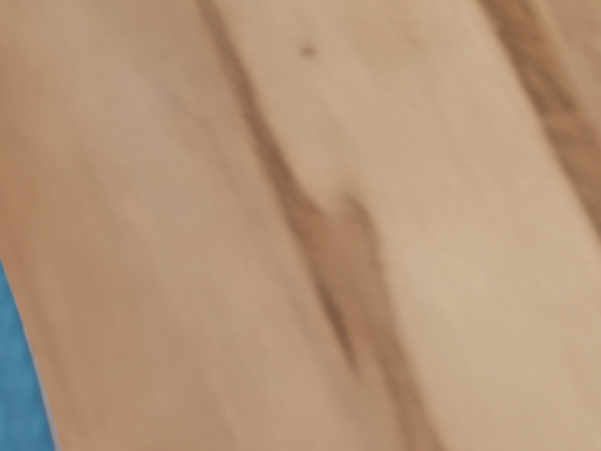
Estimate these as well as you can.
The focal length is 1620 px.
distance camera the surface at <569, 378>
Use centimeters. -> ~28 centimeters
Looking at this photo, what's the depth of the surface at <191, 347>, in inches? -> ~11 inches
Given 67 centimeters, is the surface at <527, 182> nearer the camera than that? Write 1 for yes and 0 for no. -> 1
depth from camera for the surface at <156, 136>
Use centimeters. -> ~29 centimeters
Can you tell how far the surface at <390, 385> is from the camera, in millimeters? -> ~277 millimeters
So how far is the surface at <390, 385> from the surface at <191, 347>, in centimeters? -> ~3 centimeters
